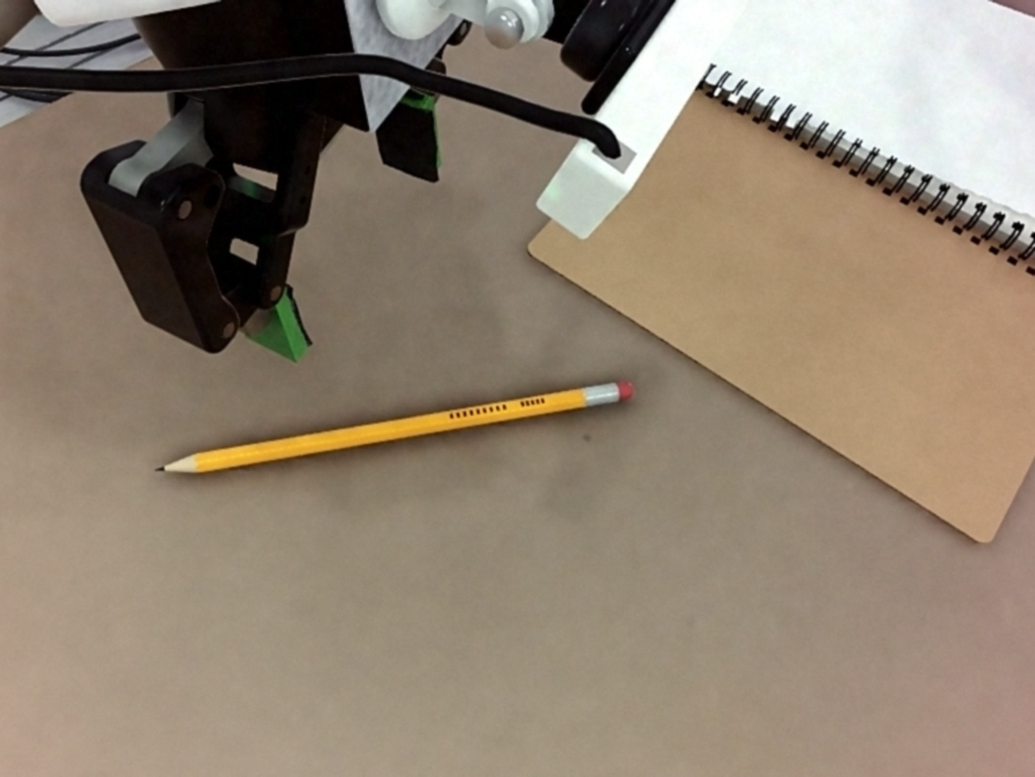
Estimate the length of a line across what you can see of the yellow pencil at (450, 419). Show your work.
Physical size ≈ 18.4 cm
Endpoints: (155, 470), (631, 389)
Size in the image = sqrt((631 - 155)^2 + (470 - 389)^2) = 483 px
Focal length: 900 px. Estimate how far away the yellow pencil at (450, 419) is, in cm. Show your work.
Depth = focal length * physical size / size in the image = 900 * 18.4 / 483 = 34.3 cm
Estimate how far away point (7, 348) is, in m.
0.36
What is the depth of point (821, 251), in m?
0.39
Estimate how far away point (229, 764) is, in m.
0.29
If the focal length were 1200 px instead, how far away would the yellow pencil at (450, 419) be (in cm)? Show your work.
Depth = focal length * physical size / size in the image = 1200 * 18.4 / 483 = 45.7 cm
